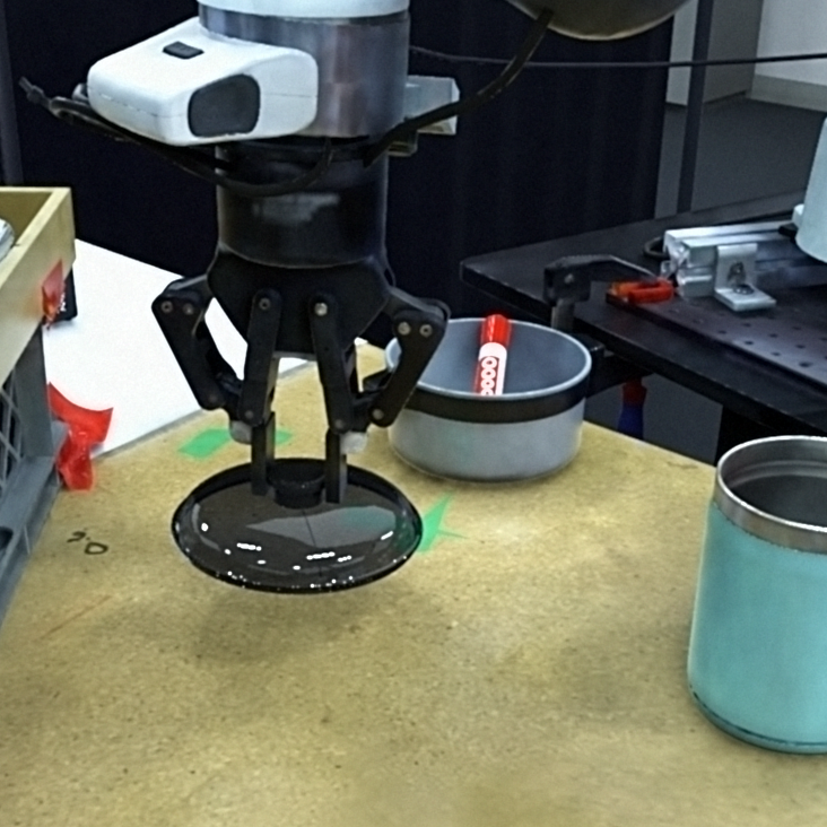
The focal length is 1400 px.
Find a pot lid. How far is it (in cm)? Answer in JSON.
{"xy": [315, 558], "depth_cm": 64.0}
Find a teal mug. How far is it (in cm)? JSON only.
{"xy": [780, 680], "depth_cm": 58.7}
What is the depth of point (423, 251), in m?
2.524
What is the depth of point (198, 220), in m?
2.090
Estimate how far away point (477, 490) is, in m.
0.822
